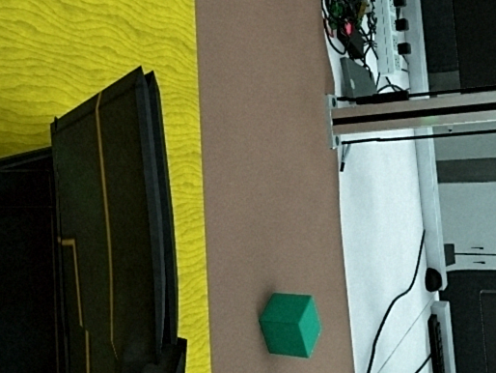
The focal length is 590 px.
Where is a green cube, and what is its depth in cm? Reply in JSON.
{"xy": [292, 314], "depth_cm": 66.1}
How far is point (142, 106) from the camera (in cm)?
16.6
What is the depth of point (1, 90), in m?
0.284
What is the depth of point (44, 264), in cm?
27.6
